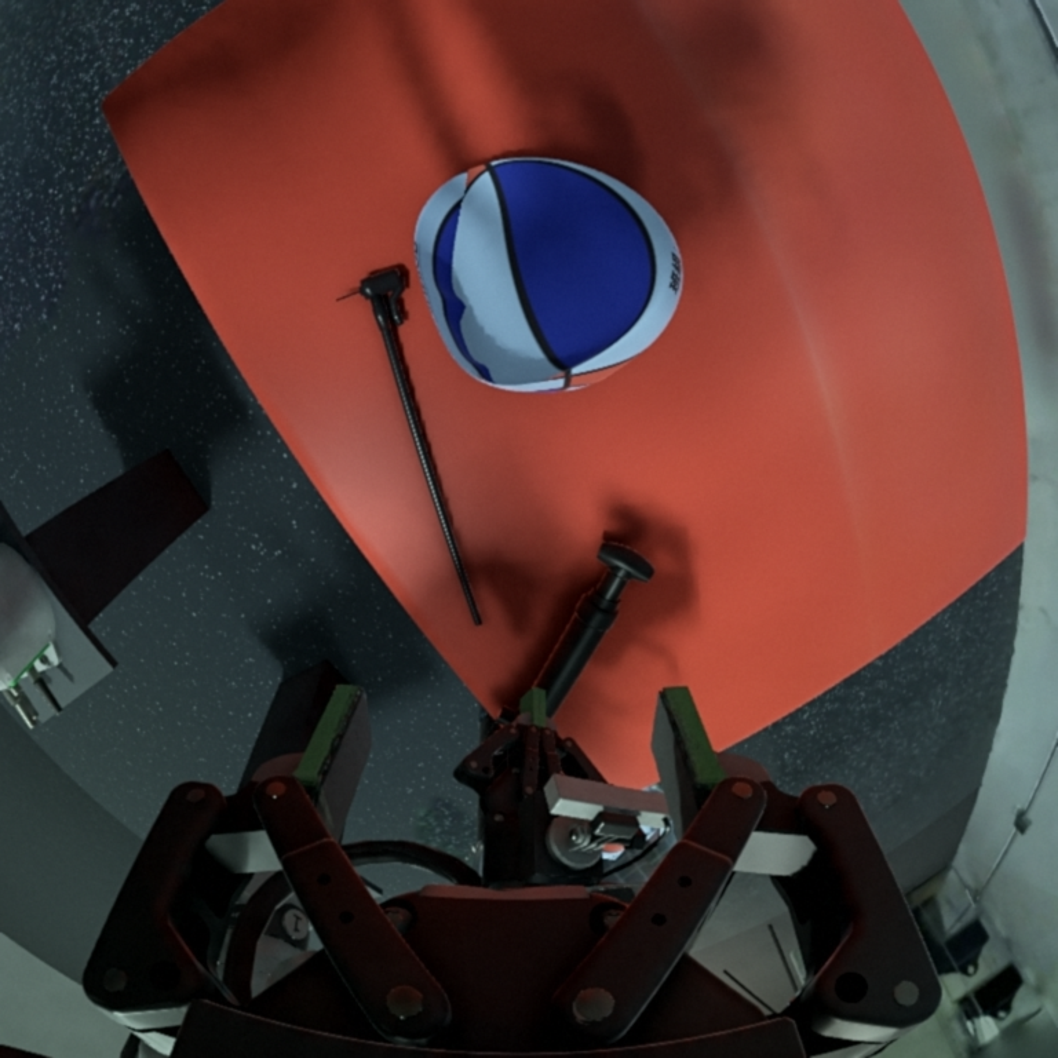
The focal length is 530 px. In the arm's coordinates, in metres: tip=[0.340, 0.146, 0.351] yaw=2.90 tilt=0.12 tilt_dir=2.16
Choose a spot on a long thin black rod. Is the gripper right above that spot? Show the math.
Long thin black rod: at (368, 289)
Spot straight below the gripper: (486, 456)
Offset right in the picture ≈ -0.079 m
Offset up in the picture ≈ 0.128 m
Picture right, in the arm's axes = (cos(yaw), sin(yaw)) = (cos(2.90), sin(2.90)) = (-0.971, 0.239)
Picture up, in the arm's axes = (-sin(yaw), cos(yaw)) = (-0.239, -0.971)
Move = offset right × picture right + offset up × picture up = -0.079 × (-0.971, 0.239) + 0.128 × (-0.239, -0.971) = (0.046, -0.143) m
Goal = tip + move = (0.340, 0.146) + (0.046, -0.143) = (0.386, 0.003) m
Distance to move = √(0.046² + (-0.143)²) = 0.150 m
Lined up (within 0.02 m)? 0.150 ≥ 0.02, so no
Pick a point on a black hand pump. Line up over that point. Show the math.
Black hand pump: at (586, 641)
Spot straight below the gripper: (486, 456)
Offset right in the picture ≈ 0.076 m
Offset up in the picture ≈ -0.151 m
Picture right, in the arm's axes = (cos(yaw), sin(yaw)) = (cos(2.90), sin(2.90)) = (-0.971, 0.239)
Picture up, in the arm's axes = (-sin(yaw), cos(yaw)) = (-0.239, -0.971)
Move = offset right × picture right + offset up × picture up = 0.076 × (-0.971, 0.239) + (-0.151) × (-0.239, -0.971) = (-0.038, 0.165) m
Goal = tip + move = (0.340, 0.146) + (-0.038, 0.165) = (0.302, 0.311) m
Distance to move = √((-0.038)² + 0.165²) = 0.169 m
Lined up before the move (within 0.02 m)? 0.169 ≥ 0.02, so no
